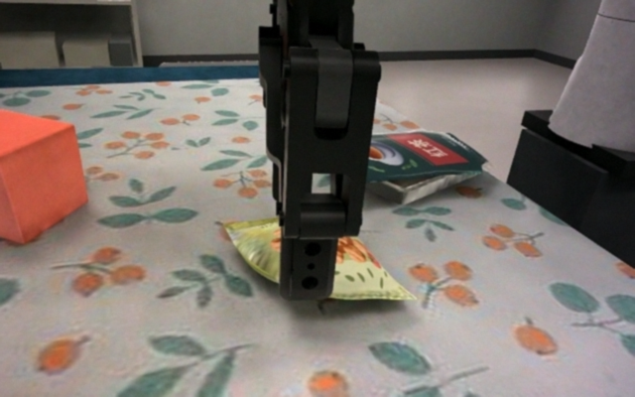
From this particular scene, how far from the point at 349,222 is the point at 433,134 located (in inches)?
15.79

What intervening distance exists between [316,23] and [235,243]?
205 millimetres

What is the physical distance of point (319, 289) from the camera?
0.594ft

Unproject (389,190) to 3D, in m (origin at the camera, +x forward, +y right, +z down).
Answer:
(0.427, 0.066, -0.008)

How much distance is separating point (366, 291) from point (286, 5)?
0.18 meters

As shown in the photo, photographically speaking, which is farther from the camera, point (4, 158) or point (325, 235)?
point (4, 158)

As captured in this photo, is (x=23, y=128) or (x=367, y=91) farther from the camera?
(x=23, y=128)

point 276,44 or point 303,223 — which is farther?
point 276,44

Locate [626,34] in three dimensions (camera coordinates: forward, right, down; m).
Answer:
(0.504, 0.337, -0.179)

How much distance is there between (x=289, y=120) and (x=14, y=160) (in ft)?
0.89

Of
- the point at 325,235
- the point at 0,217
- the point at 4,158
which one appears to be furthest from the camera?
the point at 0,217

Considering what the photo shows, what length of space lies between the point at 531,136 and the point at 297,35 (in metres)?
0.56

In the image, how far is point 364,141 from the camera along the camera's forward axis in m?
0.13

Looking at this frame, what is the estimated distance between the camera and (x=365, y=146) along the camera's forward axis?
13.4 centimetres

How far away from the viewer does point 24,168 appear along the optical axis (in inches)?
12.71

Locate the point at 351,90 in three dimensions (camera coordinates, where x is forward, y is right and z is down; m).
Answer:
(0.127, 0.009, -0.029)

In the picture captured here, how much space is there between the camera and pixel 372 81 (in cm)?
12.5

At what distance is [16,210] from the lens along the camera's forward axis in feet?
1.06

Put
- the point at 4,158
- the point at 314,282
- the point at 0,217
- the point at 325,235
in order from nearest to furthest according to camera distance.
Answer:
the point at 325,235
the point at 314,282
the point at 4,158
the point at 0,217

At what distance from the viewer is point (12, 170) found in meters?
0.31

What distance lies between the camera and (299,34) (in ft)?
0.47

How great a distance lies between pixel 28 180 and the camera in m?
0.33

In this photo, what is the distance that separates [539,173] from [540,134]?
5.3 centimetres
